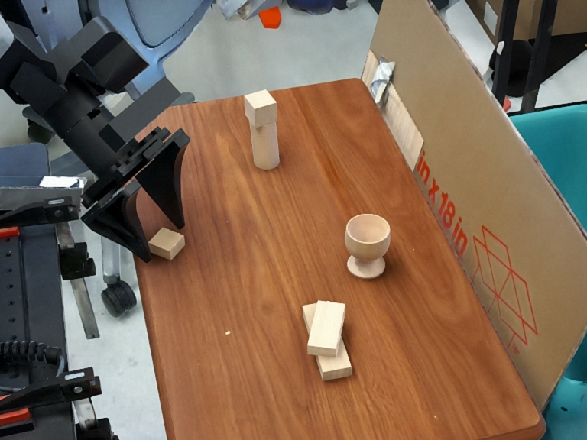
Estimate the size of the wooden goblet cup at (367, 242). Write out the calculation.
Physical span: about 7.1 cm
Edges: (367, 213), (367, 279)
Span in pixels = 279 - 213 = 66 px
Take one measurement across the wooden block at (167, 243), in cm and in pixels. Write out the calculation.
Physical span: about 3.4 cm
Edges: (152, 237), (181, 249)
Span in pixels = sqrt((181 - 152)^2 + (249 - 237)^2) = 31 px
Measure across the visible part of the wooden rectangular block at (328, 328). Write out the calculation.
Physical span: about 3.0 cm
Edges: (311, 326), (341, 331)
Span in pixels = sqrt((341 - 311)^2 + (331 - 326)^2) = 30 px
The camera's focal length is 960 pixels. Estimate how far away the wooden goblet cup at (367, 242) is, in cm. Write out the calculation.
Distance = focal length * physical span / span in pixels = 960 * 7.1 / 66 = 103.3 cm
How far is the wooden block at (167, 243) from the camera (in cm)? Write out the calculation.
Distance = focal length * physical span / span in pixels = 960 * 3.4 / 31 = 105.3 cm
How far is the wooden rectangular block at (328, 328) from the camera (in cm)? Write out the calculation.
Distance = focal length * physical span / span in pixels = 960 * 3.0 / 30 = 96.0 cm
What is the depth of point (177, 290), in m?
1.03
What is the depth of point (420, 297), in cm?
102.2
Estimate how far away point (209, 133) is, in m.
1.23
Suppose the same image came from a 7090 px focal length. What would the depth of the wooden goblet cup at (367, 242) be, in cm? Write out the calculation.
Distance = focal length * physical span / span in pixels = 7090 * 7.1 / 66 = 762.7 cm
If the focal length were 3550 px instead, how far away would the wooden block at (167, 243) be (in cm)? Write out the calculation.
Distance = focal length * physical span / span in pixels = 3550 * 3.4 / 31 = 389.4 cm
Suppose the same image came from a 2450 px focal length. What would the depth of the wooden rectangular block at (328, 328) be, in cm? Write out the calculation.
Distance = focal length * physical span / span in pixels = 2450 * 3.0 / 30 = 245.0 cm
